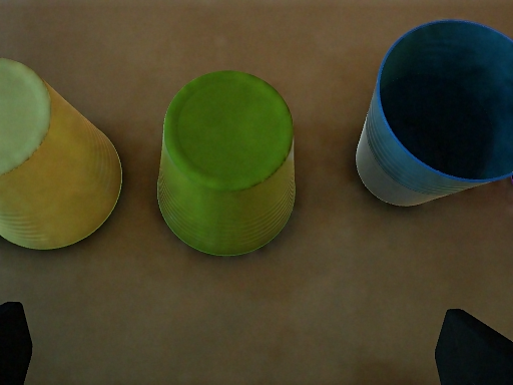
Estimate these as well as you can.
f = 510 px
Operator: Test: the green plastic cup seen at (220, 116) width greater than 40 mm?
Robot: yep
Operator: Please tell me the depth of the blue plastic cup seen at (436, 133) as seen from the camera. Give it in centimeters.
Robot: I'd estimate 25.3 cm.
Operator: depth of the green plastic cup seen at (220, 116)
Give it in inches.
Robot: Roughly 8.1 in from the viewpoint.
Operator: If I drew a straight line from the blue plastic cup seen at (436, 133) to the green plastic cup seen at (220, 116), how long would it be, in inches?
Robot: About 4.4 in, straight-line.
